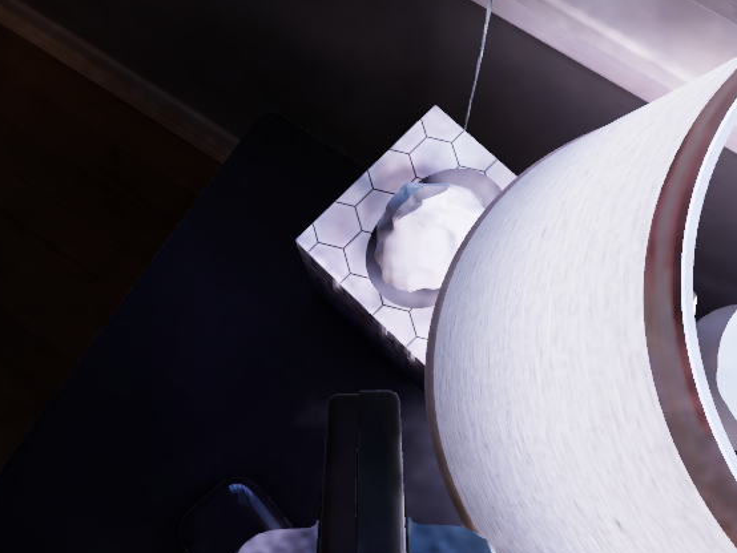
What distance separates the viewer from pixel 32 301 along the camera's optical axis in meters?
1.250

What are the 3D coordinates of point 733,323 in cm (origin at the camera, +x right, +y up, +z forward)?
(10.0, -1.3, 22.3)

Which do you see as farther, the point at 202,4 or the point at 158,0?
the point at 158,0

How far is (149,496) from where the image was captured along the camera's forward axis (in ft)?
1.775

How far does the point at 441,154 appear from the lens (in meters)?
0.454

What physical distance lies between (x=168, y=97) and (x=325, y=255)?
0.865 metres

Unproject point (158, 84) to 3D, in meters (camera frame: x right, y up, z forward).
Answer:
(-0.306, 0.280, 1.181)

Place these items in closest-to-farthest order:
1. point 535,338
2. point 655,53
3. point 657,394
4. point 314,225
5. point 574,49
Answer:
point 657,394, point 535,338, point 655,53, point 314,225, point 574,49

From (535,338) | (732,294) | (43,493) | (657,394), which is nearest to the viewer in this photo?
(657,394)

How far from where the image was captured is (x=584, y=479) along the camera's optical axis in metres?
0.191

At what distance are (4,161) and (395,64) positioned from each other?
34.78 inches

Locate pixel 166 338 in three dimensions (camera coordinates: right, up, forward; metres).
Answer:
(-0.141, -0.043, 0.565)

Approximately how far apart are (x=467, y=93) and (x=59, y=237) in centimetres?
85.6

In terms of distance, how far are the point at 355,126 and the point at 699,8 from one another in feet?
1.568

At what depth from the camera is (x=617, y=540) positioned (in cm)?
18.9

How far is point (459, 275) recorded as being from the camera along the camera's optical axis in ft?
0.989

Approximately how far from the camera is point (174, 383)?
0.558 m

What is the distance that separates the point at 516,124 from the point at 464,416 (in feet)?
1.333

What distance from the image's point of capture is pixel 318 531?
0.373ft

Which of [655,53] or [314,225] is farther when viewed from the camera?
[314,225]

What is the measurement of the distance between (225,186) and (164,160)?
75.4 cm

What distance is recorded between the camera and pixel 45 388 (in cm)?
121.8

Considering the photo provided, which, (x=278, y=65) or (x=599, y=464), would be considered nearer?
(x=599, y=464)
